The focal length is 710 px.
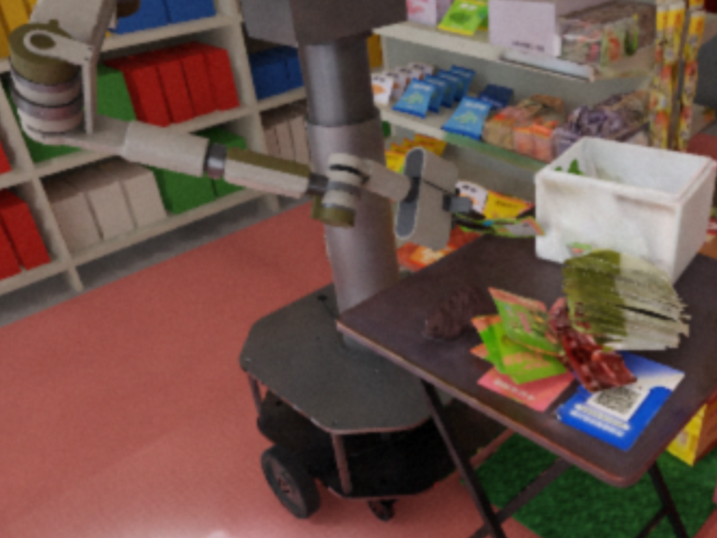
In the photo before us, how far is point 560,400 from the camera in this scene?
3.275ft

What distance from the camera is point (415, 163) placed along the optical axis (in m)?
1.160

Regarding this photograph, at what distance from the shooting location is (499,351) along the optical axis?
106.1 centimetres

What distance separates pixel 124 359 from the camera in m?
2.561

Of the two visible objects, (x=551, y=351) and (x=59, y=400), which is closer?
(x=551, y=351)

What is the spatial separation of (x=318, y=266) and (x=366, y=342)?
1.758 metres

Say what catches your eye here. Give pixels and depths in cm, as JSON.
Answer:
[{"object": "white foam box", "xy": [623, 206], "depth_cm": 118.7}, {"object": "blue card", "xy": [582, 409], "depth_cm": 97.2}]

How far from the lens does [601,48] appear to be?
1.593m

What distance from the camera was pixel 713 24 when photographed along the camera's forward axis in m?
1.923

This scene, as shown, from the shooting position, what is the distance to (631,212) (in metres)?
1.181

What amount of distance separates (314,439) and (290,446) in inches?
2.33

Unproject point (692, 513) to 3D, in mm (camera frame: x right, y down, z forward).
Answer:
(813, 599, 1614)

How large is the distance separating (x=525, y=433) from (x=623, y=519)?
2.866 ft

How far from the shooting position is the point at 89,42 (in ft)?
3.189

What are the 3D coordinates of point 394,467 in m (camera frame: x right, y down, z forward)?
(0.088, 0.477, 1.703)

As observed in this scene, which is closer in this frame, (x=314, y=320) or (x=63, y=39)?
(x=63, y=39)

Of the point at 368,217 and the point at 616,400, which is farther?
the point at 368,217

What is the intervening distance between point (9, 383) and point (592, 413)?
83.85 inches
